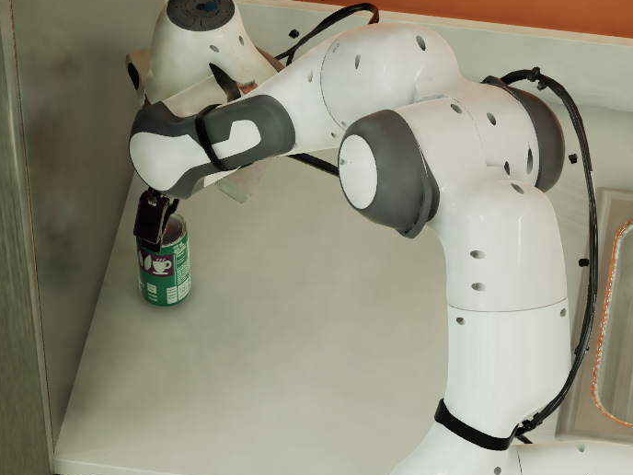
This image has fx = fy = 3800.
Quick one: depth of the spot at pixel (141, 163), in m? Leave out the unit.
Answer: 3.79
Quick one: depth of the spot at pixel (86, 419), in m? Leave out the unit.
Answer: 4.07
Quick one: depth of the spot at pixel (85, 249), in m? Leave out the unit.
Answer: 4.06
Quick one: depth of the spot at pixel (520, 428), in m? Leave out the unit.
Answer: 3.50
